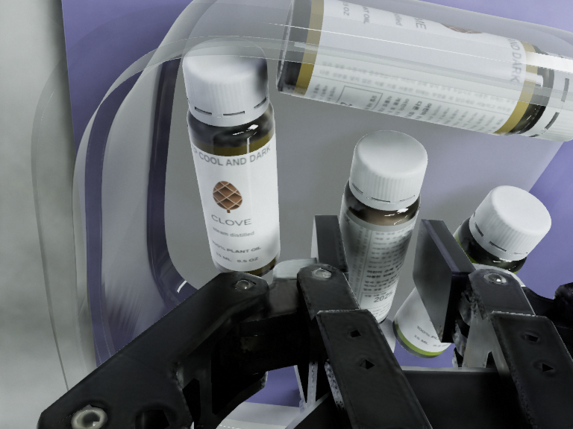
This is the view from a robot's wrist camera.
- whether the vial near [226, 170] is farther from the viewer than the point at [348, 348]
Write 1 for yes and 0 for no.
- 1
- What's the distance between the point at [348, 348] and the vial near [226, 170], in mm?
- roughly 67 millimetres
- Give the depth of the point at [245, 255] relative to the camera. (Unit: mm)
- roughly 173 millimetres
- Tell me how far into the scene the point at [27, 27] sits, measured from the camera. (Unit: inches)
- roughly 5.9 inches
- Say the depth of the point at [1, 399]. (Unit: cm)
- roughly 32.2 centimetres
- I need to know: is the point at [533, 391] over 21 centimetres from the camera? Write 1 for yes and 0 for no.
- 0
